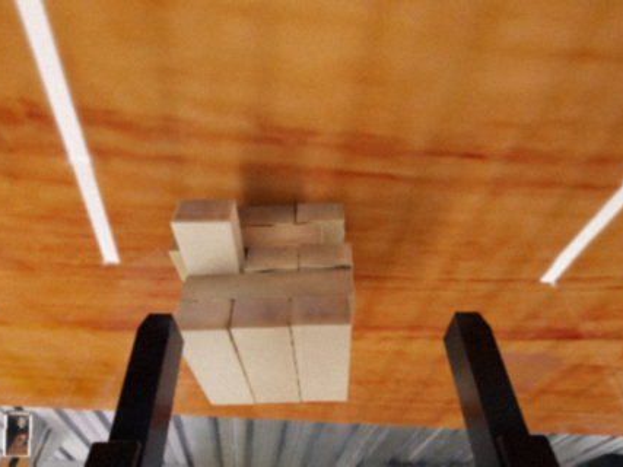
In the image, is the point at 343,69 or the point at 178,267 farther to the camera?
the point at 178,267

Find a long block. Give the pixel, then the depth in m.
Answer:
(197, 242), 0.162 m

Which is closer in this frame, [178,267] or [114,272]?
[178,267]

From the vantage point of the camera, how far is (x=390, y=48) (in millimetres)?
150

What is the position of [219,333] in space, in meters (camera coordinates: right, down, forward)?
(-0.037, 0.040, 0.157)

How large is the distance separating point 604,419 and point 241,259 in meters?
0.476

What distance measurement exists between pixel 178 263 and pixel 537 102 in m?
0.179

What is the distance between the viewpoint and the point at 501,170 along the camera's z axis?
19.1 centimetres

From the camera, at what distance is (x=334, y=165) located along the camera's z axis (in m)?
0.189

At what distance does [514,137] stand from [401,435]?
1.335 ft

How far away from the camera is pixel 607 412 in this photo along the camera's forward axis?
1.363 ft

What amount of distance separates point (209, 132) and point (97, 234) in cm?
10.0

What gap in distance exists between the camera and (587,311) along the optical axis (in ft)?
0.918

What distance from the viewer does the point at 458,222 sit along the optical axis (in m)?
0.216

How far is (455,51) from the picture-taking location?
0.151m

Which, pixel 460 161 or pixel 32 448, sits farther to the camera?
pixel 32 448

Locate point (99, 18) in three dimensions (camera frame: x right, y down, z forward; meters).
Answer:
(-0.077, -0.078, 0.142)

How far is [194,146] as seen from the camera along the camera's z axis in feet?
0.593
